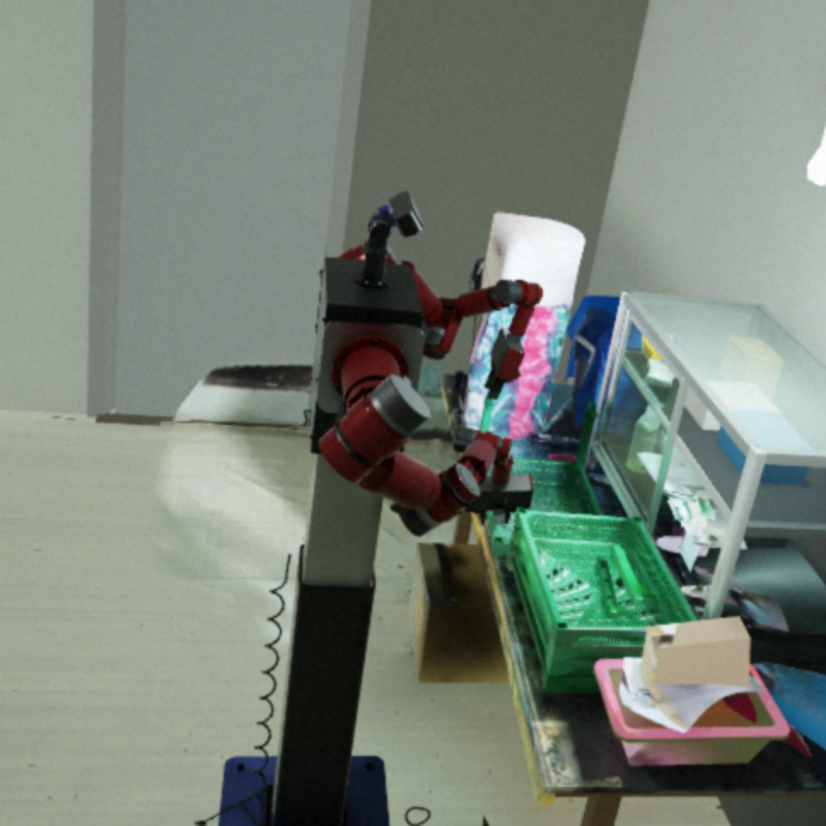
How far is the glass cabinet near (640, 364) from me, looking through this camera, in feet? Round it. 8
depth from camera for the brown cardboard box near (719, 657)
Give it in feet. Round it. 6
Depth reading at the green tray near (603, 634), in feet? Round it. 6
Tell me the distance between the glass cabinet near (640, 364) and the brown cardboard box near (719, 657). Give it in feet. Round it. 3
